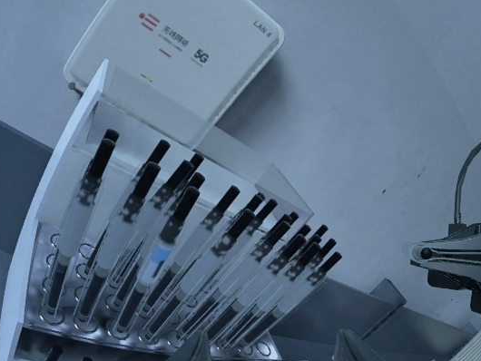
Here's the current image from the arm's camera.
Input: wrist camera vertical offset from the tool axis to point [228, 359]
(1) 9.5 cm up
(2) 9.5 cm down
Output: 2
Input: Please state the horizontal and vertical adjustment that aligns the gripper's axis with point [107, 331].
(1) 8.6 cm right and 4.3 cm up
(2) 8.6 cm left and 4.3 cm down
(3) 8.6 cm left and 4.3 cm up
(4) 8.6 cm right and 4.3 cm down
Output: 2
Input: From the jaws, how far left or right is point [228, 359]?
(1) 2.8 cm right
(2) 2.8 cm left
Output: 2
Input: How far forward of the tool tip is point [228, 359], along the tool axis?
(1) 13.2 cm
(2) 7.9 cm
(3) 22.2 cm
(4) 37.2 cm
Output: 2
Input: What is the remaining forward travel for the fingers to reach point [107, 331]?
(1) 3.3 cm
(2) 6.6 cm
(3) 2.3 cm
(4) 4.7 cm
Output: 4
